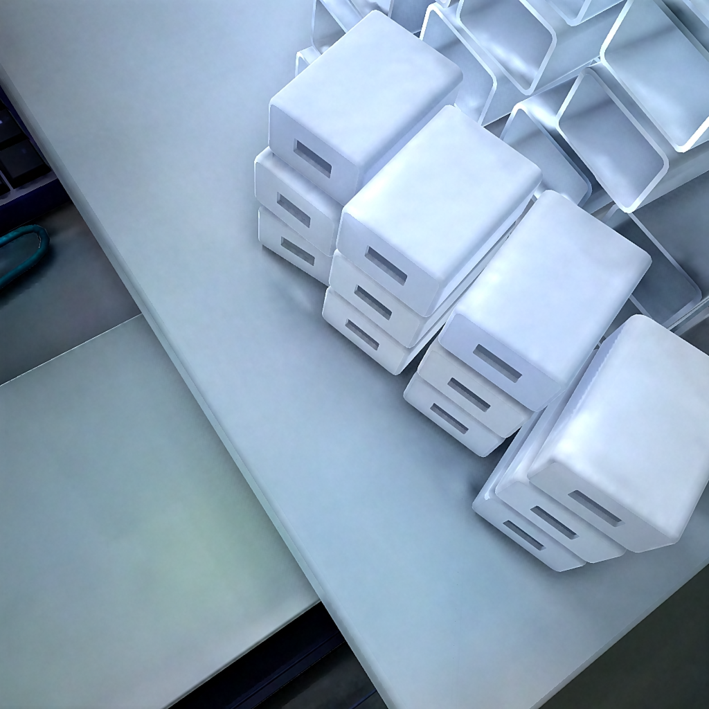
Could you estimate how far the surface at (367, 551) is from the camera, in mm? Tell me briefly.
Approximately 217 mm.
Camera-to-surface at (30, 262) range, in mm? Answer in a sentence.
The surface at (30, 262) sits about 305 mm away.
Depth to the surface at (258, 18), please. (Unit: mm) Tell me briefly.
Approximately 291 mm.
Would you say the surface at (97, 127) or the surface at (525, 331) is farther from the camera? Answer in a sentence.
The surface at (97, 127) is deeper.
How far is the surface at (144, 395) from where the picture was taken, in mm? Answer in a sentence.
The depth is 266 mm.
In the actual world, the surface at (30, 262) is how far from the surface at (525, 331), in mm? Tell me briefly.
Estimated: 224 mm.
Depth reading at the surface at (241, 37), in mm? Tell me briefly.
About 287 mm from the camera.
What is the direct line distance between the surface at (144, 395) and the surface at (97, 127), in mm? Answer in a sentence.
That's roughly 99 mm.
